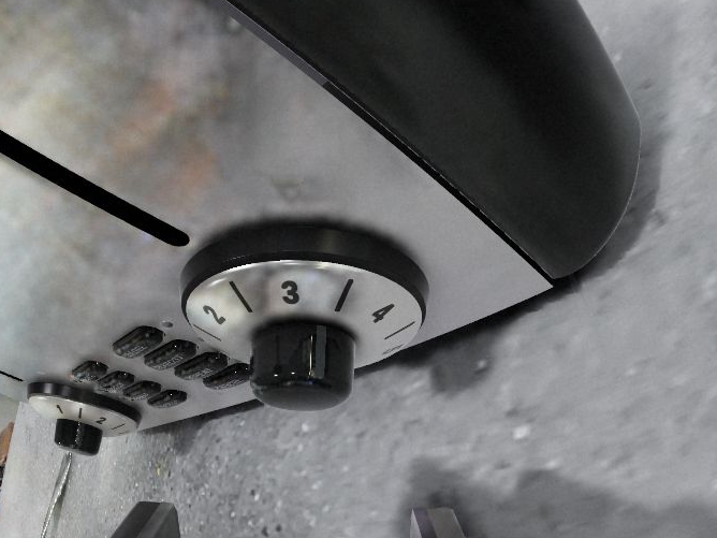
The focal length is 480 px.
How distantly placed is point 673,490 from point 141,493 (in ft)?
0.75

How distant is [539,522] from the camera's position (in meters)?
0.09

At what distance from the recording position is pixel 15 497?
39.6 cm

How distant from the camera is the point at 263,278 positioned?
7.8 centimetres

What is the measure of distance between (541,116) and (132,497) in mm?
254

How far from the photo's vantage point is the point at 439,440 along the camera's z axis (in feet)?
0.39

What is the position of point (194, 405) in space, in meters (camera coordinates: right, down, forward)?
(-0.059, 0.051, 0.165)

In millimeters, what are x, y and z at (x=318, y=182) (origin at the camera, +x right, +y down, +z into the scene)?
(-6, -13, 70)

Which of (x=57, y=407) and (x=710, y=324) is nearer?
(x=710, y=324)

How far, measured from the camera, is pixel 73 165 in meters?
0.06

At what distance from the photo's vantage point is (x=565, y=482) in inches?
3.65

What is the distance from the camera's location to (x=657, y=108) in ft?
0.35

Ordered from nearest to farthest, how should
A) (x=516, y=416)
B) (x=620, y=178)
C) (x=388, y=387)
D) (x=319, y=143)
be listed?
(x=319, y=143) → (x=620, y=178) → (x=516, y=416) → (x=388, y=387)

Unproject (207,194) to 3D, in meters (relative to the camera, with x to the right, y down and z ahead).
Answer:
(-0.023, -0.011, 0.071)

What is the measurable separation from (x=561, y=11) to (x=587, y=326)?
0.230ft

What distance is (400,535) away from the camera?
0.11 m

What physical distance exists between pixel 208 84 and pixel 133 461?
242 millimetres

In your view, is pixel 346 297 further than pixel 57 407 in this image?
No

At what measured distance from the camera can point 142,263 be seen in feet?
0.28

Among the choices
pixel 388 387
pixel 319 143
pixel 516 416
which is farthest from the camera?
pixel 388 387

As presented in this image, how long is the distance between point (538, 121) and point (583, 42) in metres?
0.02

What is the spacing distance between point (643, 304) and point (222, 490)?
158 mm

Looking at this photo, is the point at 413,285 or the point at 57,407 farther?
the point at 57,407
